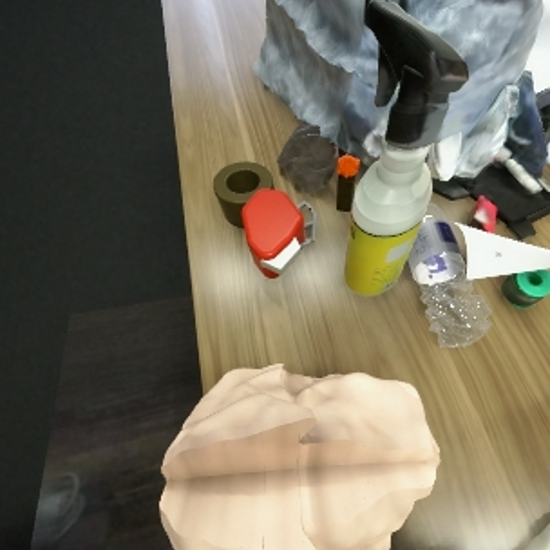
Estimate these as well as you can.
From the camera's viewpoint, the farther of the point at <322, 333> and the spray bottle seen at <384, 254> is the point at <322, 333>.
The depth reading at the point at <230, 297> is 16 in.
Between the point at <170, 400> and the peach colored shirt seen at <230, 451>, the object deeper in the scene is the point at <170, 400>.
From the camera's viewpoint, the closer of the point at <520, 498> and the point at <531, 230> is the point at <520, 498>.
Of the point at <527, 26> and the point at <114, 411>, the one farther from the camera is the point at <114, 411>.
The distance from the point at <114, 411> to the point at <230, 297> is 35 in.
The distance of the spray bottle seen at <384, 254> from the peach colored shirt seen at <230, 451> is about 9 in.
